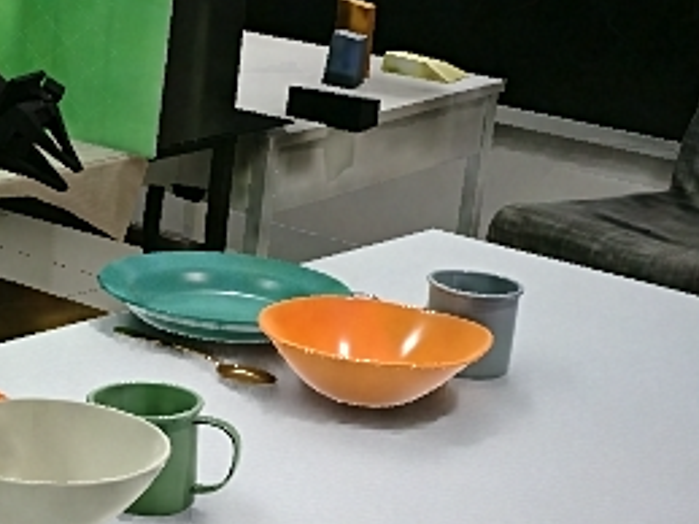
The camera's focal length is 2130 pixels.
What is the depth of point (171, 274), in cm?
214.9
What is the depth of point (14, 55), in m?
2.89
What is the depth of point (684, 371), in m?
2.03
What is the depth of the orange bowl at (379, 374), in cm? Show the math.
Physical size ≈ 16.7 cm
Edges: (267, 336), (461, 368)
Apparent size = √((461 − 267)² + (368 − 336)²) = 197 px
Depth = focal length × physical size / apparent size = 2130 × 16.7 / 197 = 180.6 cm
